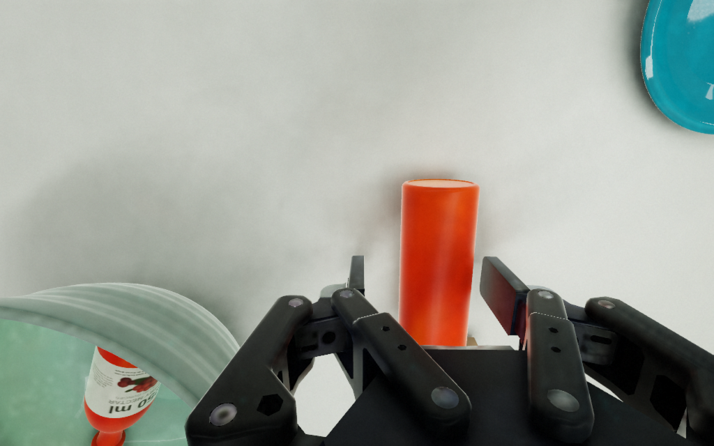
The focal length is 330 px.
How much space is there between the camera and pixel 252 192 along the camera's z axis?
17.7 cm

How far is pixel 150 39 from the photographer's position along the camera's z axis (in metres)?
0.16

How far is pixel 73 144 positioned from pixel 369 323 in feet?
0.61

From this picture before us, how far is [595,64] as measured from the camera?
15.2 cm

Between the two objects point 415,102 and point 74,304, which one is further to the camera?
point 415,102

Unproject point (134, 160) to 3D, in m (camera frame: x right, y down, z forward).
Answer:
(-0.120, -0.034, 0.175)

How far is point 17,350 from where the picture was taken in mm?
168

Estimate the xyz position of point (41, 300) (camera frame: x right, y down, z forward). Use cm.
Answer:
(-11.1, 2.7, 11.4)

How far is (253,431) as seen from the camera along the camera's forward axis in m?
0.07

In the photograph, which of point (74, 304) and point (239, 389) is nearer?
point (239, 389)

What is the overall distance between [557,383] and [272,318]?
0.265ft

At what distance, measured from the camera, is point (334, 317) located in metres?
0.12

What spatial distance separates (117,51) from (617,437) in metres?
0.23

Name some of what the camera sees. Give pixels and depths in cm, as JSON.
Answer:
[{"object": "red toy squeeze bottle", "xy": [440, 266], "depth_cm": 14.5}]

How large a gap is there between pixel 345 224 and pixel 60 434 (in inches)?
8.05

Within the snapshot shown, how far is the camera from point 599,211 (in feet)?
0.56

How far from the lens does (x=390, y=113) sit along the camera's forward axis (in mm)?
162

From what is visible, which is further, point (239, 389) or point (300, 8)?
point (300, 8)
